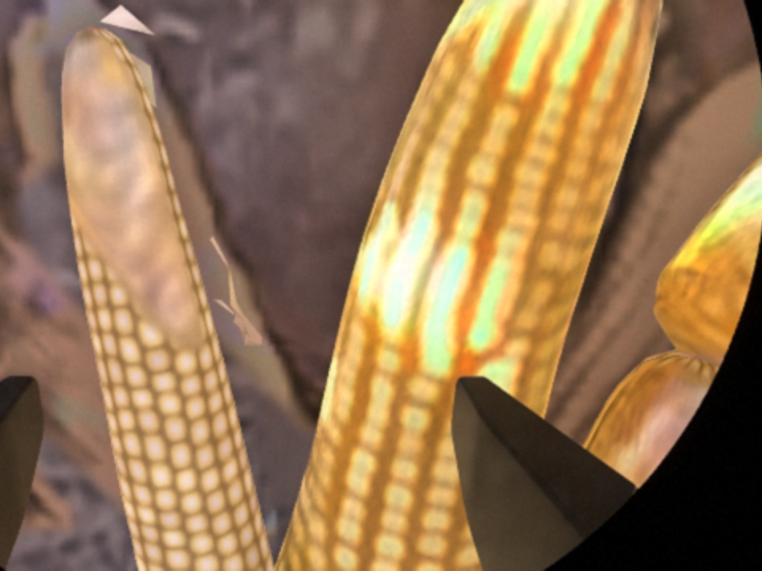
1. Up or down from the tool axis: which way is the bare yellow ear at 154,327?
down
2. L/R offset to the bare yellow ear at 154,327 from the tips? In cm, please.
2.4 centimetres left
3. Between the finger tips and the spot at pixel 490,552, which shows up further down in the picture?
the spot at pixel 490,552
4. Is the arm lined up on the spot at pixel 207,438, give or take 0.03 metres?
no
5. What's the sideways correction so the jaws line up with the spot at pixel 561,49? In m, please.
0.063 metres right
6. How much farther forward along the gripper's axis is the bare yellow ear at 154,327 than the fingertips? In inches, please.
2.5 inches
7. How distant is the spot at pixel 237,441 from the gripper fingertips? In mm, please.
87 millimetres
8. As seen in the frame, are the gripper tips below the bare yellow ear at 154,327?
yes
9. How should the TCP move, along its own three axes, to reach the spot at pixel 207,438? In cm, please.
1.2 centimetres left / 5.1 centimetres down / 5.8 centimetres forward
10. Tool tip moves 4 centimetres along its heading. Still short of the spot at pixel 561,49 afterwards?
yes
